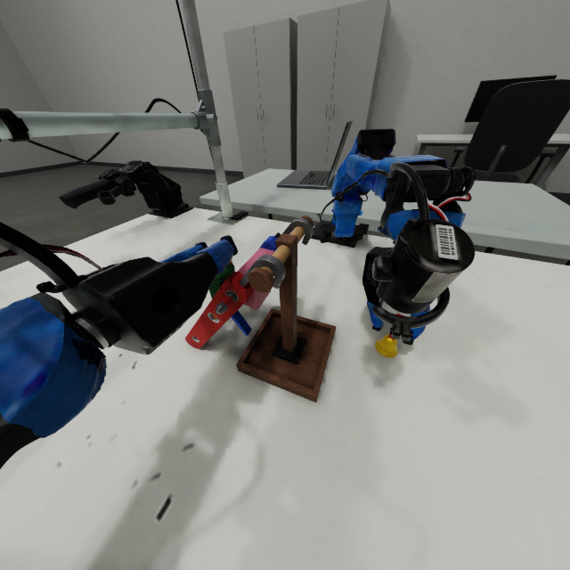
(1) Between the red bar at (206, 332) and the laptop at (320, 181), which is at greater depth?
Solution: The laptop.
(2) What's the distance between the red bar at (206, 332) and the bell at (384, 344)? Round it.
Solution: Best guess: 9 inches.
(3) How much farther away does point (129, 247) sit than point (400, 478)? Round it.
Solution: Looks like 13 inches.
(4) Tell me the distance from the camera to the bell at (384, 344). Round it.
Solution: Somewhere near 10 inches.
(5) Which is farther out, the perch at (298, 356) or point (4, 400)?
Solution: I'd go with the perch at (298, 356).
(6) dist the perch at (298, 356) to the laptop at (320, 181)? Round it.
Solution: About 34 inches.
